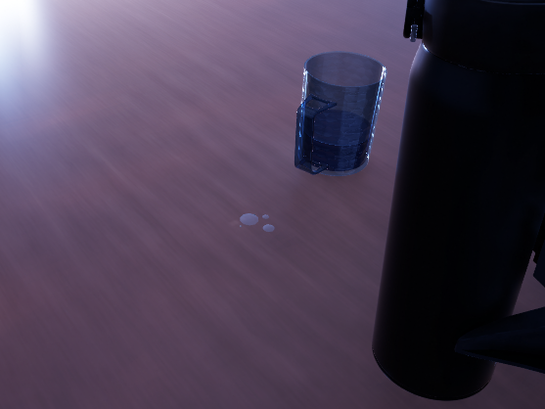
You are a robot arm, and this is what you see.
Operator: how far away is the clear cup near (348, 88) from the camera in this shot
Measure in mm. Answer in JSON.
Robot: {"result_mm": 541}
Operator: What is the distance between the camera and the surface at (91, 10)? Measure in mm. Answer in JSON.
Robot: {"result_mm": 919}
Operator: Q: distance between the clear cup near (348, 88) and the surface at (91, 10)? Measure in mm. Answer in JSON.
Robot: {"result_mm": 545}
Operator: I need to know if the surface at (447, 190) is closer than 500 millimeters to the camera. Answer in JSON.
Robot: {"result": true}
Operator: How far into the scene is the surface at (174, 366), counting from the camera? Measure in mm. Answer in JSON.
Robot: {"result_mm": 413}
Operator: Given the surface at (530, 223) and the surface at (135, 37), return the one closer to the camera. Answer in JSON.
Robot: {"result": "surface at (530, 223)"}
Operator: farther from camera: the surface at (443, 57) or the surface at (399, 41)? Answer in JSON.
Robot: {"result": "surface at (399, 41)"}
